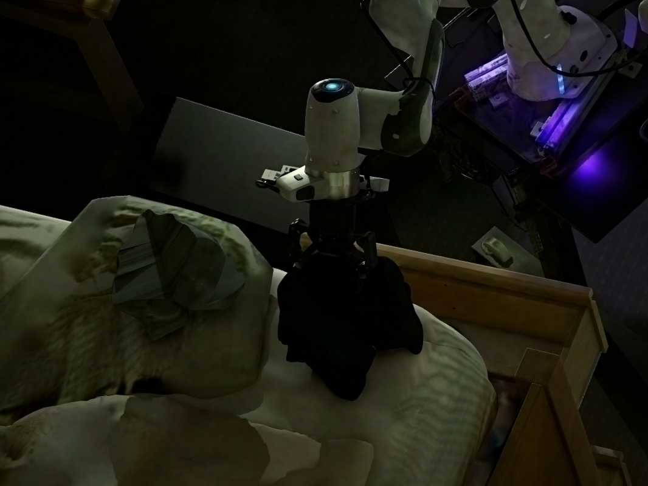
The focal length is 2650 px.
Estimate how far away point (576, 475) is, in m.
4.72
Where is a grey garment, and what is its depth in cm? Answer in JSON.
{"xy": [154, 293], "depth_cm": 439.1}
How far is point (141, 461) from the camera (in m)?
4.28
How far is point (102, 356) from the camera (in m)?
4.48
